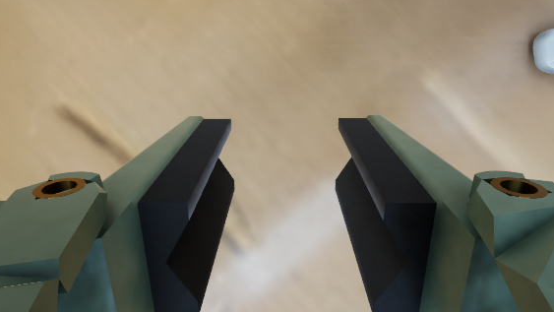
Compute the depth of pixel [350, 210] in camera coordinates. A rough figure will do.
approximately 9 centimetres
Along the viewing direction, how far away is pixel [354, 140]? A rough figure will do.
approximately 8 centimetres
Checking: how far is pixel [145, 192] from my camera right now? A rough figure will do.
approximately 6 centimetres
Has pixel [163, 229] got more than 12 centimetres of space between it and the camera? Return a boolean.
false
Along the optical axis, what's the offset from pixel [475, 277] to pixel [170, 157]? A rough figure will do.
approximately 3 centimetres
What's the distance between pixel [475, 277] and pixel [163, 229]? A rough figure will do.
approximately 4 centimetres
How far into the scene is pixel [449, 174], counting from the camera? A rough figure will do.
approximately 6 centimetres
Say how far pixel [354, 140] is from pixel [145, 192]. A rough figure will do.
approximately 5 centimetres
